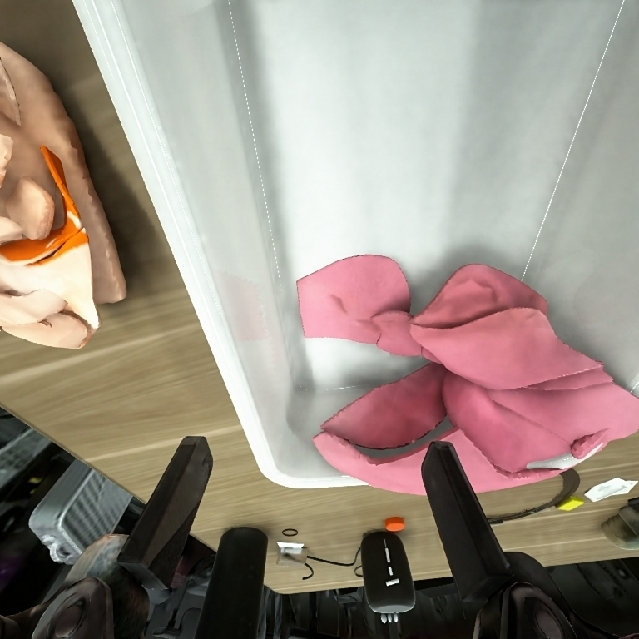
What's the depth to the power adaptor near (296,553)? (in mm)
527 mm.
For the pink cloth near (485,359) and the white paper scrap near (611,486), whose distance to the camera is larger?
The white paper scrap.
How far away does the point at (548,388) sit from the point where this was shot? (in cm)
17.0 cm.
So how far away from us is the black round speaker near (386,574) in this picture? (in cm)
43.5 cm.
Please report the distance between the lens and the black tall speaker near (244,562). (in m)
0.433 m.
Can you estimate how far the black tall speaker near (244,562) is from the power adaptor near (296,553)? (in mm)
149 mm.
